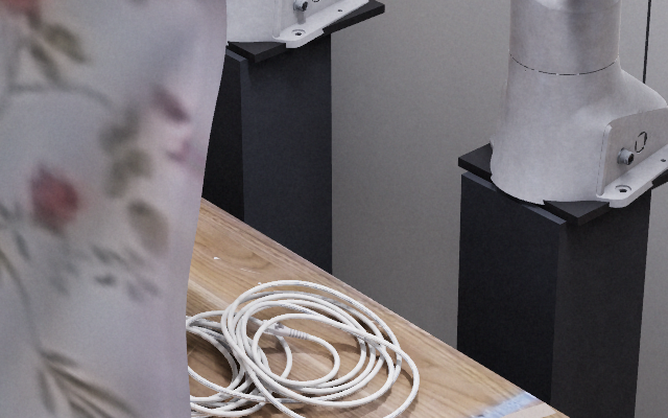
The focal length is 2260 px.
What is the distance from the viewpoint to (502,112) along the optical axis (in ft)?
7.619

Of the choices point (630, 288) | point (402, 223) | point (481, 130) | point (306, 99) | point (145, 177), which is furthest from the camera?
point (402, 223)

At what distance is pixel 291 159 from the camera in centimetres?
271.1

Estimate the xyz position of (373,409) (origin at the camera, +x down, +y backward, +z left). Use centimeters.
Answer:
(17.5, -198.6, -3.4)

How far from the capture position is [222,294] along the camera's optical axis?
215.1cm

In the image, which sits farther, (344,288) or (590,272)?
(590,272)

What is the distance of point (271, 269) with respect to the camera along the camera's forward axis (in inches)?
86.24

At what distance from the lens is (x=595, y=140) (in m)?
2.261

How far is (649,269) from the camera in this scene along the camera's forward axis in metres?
3.117

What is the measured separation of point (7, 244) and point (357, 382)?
91.4 cm

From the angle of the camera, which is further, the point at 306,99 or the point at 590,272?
the point at 306,99

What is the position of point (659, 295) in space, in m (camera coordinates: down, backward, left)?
(0.119, -3.121, -0.449)

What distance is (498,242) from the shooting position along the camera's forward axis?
2.349 meters

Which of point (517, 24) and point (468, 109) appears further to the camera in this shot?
point (468, 109)

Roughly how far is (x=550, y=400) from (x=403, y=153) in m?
1.115

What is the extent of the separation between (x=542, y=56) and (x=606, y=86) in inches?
3.06

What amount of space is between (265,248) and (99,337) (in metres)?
1.145

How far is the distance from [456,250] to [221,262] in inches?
49.63

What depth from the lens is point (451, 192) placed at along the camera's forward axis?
338.9 cm

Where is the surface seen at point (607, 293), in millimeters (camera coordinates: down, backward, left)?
(88, -2371, -287)

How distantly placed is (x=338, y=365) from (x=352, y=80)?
4.876 feet

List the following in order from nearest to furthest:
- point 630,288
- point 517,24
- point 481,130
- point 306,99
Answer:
point 517,24 → point 630,288 → point 306,99 → point 481,130

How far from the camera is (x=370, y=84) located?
3.448 m
